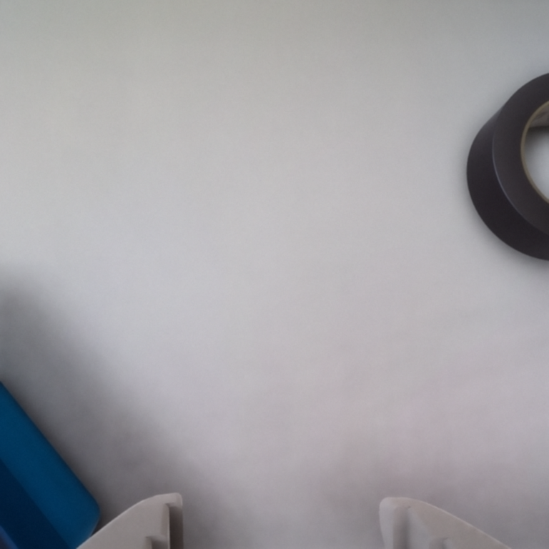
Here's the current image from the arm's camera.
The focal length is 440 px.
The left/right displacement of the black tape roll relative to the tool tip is 7 cm right.
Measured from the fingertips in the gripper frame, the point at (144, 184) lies 5 cm left, 7 cm up and 8 cm forward.
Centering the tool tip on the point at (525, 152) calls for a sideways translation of 9 cm right.
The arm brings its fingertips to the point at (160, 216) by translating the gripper 4 cm left, 6 cm up and 8 cm forward.
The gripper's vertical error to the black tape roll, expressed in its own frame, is 8 cm up.
